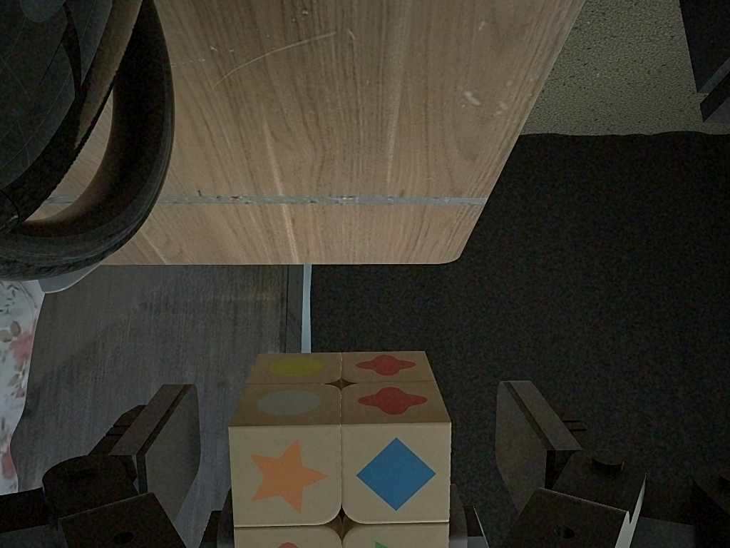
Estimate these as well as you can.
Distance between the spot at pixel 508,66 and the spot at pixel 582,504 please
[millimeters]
About 418 millimetres, straight-line.
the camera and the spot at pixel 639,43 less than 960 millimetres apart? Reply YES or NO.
NO
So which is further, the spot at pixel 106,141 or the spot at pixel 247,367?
The more distant is the spot at pixel 247,367.
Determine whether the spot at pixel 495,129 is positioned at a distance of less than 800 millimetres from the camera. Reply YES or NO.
YES
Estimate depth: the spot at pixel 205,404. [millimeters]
It's about 1948 millimetres away.
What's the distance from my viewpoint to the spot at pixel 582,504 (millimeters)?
Somewhere near 86 millimetres.
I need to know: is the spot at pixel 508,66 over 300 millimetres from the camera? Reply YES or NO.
YES
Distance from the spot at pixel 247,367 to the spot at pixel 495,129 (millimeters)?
approx 1576 millimetres
